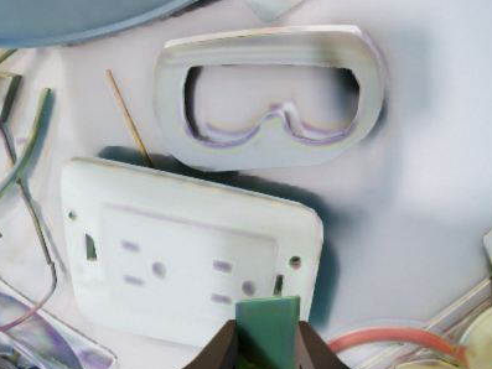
TCP to the white wall outlet along tool axis (centimetres):
3.1
sideways move to the white wall outlet (centimetres):
left: 2.6
wrist cam up-down from the gripper's centerline to the white wall outlet (centimetres):
up: 2.0
